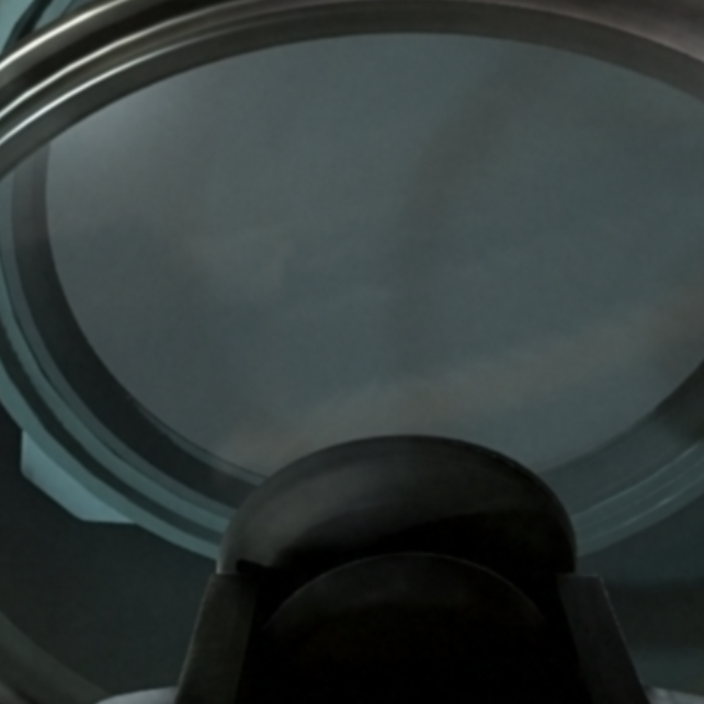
Q: Say how far the surface at (700,701) is from the surface at (569,9).
A: Looks like 3.3 inches.
Q: Depth estimate for the surface at (569,9), please.
A: Roughly 4.9 inches.
Q: I wonder if the surface at (355,484) is further away from the camera than the surface at (700,701). Yes or no?
A: Yes
Q: Please report the distance between the lens and the surface at (331,496).
A: About 5.9 inches from the camera.
Q: What is the distance between the camera and the surface at (457,22)?
A: It's 4.9 inches away.
